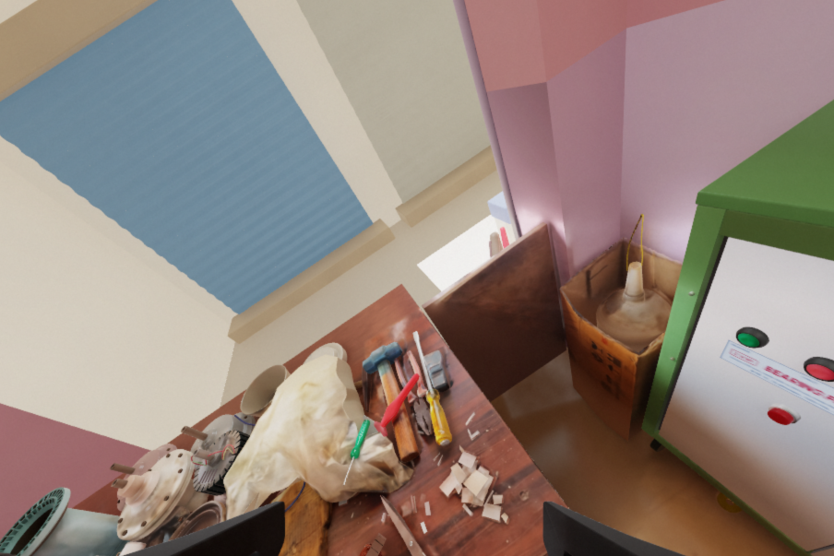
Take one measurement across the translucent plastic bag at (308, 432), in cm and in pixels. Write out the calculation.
Physical span ≈ 24.7 cm
Endpoints: (298, 368), (319, 495)
Apparent span = √((319 - 298)² + (495 - 368)²) = 129 px
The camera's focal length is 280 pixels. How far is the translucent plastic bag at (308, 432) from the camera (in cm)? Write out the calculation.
Depth = focal length × physical span / apparent span = 280 × 24.7 / 129 = 53.6 cm
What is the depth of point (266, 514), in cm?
8.6
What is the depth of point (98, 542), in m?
0.623
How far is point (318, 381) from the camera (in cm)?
56.7
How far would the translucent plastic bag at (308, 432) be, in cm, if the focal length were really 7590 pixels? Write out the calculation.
Depth = focal length × physical span / apparent span = 7590 × 24.7 / 129 = 1453.3 cm
